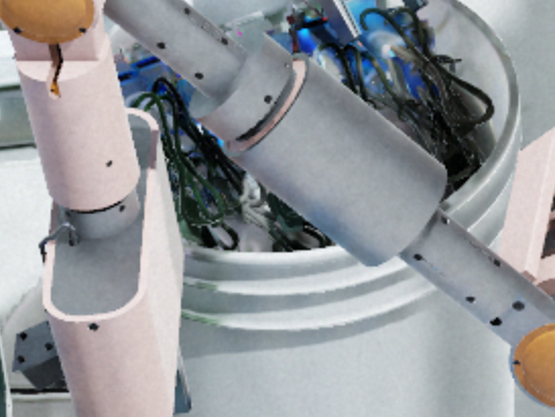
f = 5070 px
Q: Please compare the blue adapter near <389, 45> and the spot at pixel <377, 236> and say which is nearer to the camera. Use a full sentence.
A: For the blue adapter near <389, 45> versus the spot at pixel <377, 236>, closer to the camera is the spot at pixel <377, 236>.
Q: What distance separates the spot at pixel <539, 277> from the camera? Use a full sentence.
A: The spot at pixel <539, 277> has a depth from the camera of 241 cm.
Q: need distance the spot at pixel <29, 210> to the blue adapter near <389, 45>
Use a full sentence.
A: The spot at pixel <29, 210> and the blue adapter near <389, 45> are 52 cm apart.
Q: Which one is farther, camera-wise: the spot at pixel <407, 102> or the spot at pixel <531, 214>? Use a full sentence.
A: Seen from the camera, of the spot at pixel <407, 102> and the spot at pixel <531, 214> the further one is the spot at pixel <407, 102>.
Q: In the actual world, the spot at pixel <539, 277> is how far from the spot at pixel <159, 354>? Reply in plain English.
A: Straight-line distance, the spot at pixel <539, 277> to the spot at pixel <159, 354>: 20 cm.
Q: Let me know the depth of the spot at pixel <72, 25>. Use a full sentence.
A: The depth at the spot at pixel <72, 25> is 226 cm.
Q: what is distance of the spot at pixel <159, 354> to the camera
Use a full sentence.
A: From where the picture was taken, the spot at pixel <159, 354> is about 233 cm away.
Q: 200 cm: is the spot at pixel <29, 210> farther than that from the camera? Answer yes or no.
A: Yes.
